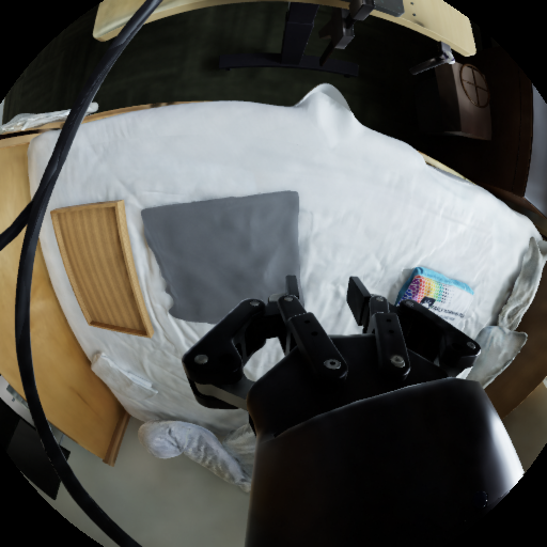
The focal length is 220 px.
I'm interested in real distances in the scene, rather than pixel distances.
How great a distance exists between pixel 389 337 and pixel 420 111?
4.164 ft

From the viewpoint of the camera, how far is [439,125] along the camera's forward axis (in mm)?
644

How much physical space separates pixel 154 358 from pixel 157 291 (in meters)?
0.294

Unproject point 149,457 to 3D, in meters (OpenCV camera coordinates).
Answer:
(-0.737, 1.091, 0.839)

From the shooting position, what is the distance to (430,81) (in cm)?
55.6

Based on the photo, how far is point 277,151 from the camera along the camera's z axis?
1.125 ft

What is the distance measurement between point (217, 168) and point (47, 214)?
1.668ft

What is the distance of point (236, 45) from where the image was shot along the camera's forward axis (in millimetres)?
620

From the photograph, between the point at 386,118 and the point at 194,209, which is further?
the point at 386,118

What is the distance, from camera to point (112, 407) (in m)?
0.873

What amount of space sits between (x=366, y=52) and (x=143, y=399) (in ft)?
6.315

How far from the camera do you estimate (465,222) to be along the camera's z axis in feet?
1.312

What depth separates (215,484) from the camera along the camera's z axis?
80.1cm

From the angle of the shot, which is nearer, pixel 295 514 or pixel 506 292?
pixel 295 514

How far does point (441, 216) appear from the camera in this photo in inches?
15.89

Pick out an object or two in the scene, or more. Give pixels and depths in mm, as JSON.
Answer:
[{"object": "wooden tray wall", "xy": [120, 202], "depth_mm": 358}, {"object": "light grey crumpled blanket", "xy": [153, 433], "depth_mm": 725}]

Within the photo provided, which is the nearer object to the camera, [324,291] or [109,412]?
[324,291]

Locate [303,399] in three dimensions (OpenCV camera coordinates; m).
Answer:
(0.010, 0.040, 0.063)
